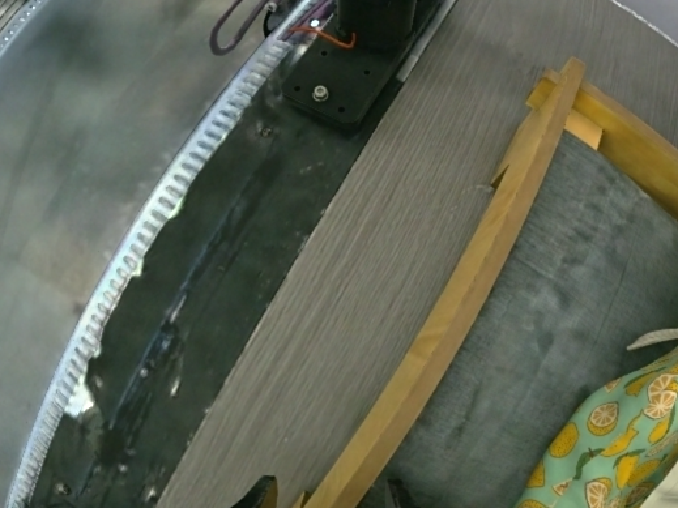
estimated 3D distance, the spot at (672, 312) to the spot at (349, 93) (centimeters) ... 28
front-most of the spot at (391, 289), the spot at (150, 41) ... spot at (391, 289)
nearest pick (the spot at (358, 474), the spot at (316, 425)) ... spot at (358, 474)
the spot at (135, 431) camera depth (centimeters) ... 27
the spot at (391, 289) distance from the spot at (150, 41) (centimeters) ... 33
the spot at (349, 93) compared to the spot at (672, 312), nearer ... spot at (672, 312)
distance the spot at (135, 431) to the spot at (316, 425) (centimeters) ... 14
